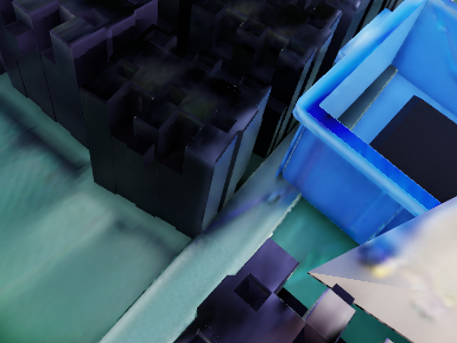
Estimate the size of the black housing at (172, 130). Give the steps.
Actual size ~ 14.0 cm
Opposite edges: (83, 84), (245, 169)
Size in the image = sqrt((245 - 83)**2 + (169 - 84)**2) = 183 px
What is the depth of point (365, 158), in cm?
34.1
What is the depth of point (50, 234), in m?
0.38
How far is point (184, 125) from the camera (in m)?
0.33
